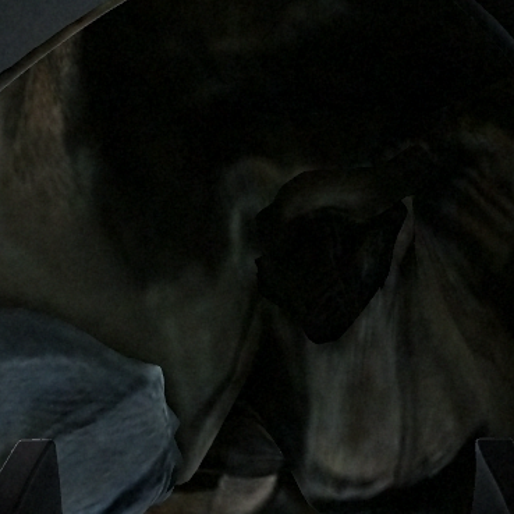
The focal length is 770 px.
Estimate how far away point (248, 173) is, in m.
0.434
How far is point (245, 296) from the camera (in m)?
0.370
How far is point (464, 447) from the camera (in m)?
0.337
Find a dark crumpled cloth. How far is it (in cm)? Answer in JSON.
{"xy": [353, 222], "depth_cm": 33.7}
